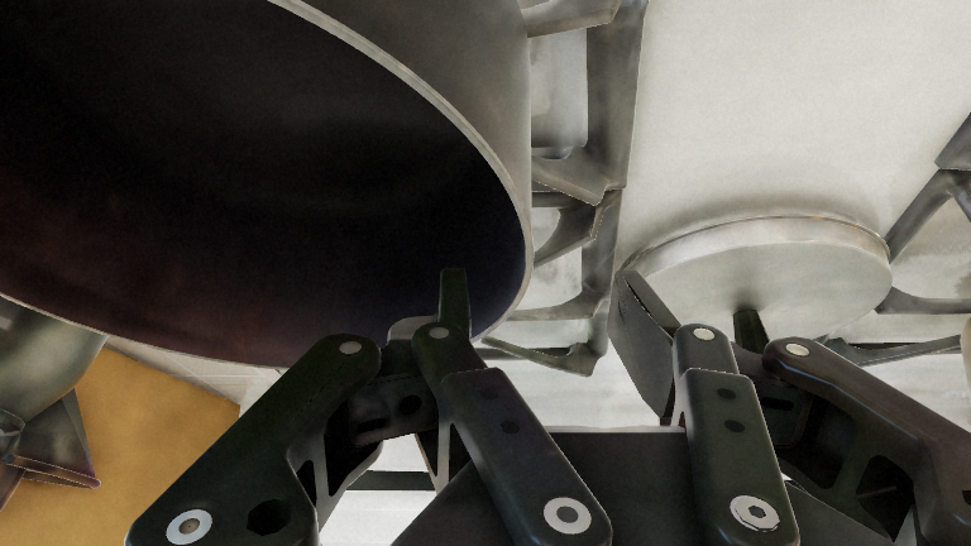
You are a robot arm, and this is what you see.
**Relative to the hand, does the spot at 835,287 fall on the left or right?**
right

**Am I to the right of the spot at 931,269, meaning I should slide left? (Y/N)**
N

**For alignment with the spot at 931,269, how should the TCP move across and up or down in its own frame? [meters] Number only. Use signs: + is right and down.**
[0.289, 0.075]

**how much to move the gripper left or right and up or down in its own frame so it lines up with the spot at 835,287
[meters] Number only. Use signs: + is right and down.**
[0.190, 0.062]

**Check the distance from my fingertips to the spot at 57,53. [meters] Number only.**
0.193

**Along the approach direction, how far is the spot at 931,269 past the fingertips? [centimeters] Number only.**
17.5

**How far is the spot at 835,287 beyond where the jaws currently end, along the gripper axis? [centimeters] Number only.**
12.7

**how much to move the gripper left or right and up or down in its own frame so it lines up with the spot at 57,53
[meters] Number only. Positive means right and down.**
[-0.165, -0.065]

